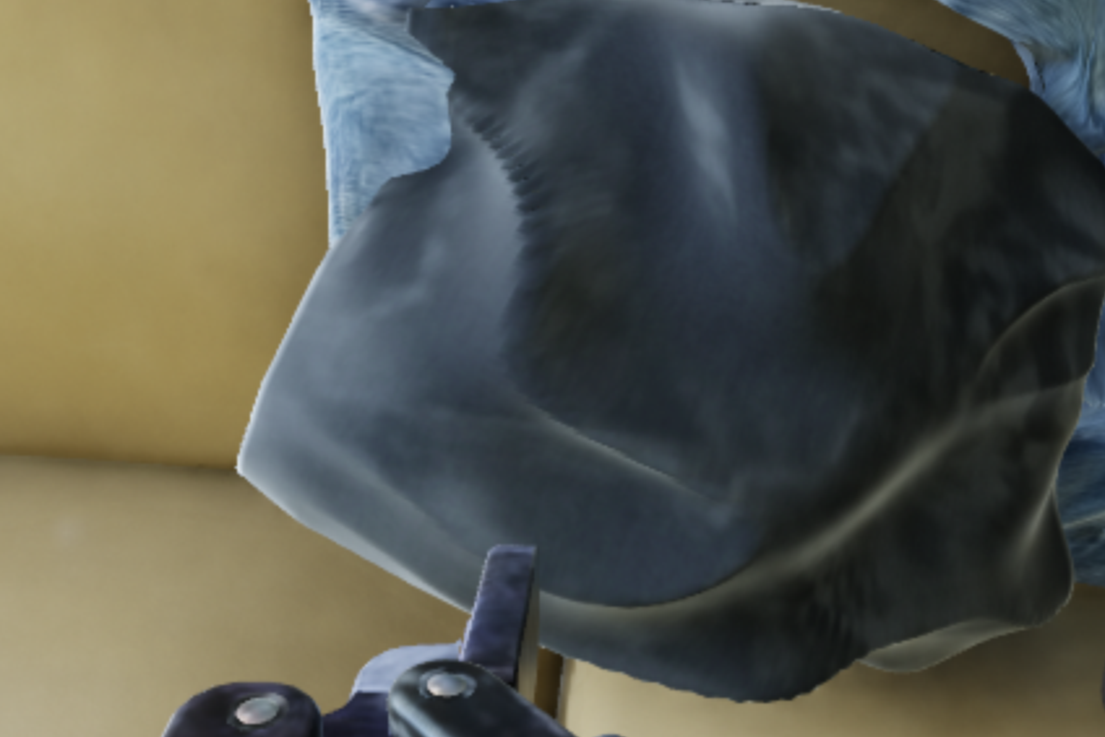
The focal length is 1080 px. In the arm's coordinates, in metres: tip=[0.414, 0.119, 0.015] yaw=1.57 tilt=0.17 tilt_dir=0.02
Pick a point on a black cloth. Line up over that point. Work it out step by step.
Black cloth: at (621, 285)
Spot straight below the gripper: (769, 393)
Gap right in the picture ≈ -0.033 m
Gap up in the picture ≈ 0.017 m
Picture right, in the arm's axes = (cos(yaw), sin(yaw)) = (cos(1.57), sin(1.57)) = (0.001, 1.000)
Picture up, in the arm's axes = (-sin(yaw), cos(yaw)) = (-1.000, 0.001)
Move = gap right · picture right + gap up · picture up = -0.033 · (0.001, 1.000) + 0.017 · (-1.000, 0.001) = (-0.017, -0.033) m
New position = tip + move = (0.414, 0.119) + (-0.017, -0.033) = (0.397, 0.086) m
Distance to move = √((-0.017)² + (-0.033)²) = 0.037 m
Already lined up (within 0.02 m)? 0.037 ≥ 0.02, so no
